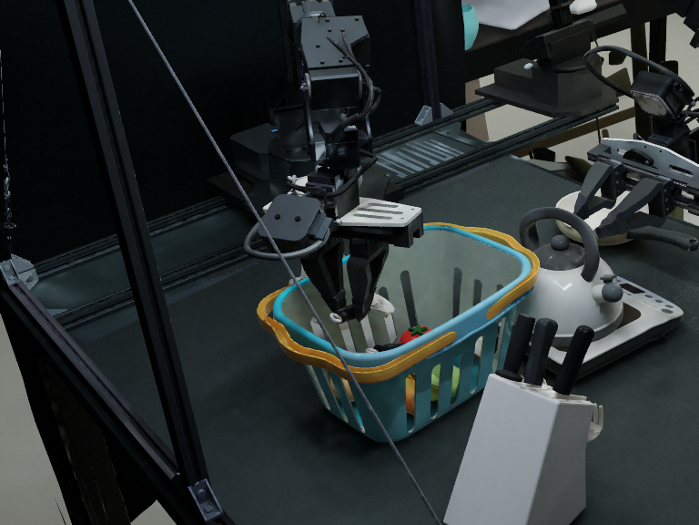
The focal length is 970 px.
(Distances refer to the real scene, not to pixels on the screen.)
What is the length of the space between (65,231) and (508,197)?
64.1 cm

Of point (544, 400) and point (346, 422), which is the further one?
point (346, 422)

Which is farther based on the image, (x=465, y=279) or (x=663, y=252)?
(x=663, y=252)

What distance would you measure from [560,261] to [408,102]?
2.444ft

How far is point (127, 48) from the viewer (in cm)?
135.9

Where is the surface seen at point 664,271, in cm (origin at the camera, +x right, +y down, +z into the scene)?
(38.1, 1.0, 117.6)

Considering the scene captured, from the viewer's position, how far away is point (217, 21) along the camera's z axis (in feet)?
4.873

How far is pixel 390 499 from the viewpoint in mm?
886

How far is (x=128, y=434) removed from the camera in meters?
1.017

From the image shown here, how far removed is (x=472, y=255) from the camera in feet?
3.428

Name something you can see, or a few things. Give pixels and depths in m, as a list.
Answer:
- kitchen knife (537, 347): 0.793 m

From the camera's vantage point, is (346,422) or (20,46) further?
(20,46)

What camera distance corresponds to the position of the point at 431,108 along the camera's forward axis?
165.5 centimetres

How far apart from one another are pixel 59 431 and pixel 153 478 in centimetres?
60.0

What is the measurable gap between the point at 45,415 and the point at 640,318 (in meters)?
0.902

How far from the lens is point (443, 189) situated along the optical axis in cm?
146.2

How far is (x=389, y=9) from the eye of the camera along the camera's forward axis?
157.5cm

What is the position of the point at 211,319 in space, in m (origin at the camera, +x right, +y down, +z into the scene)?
(-0.171, 0.071, 1.210)
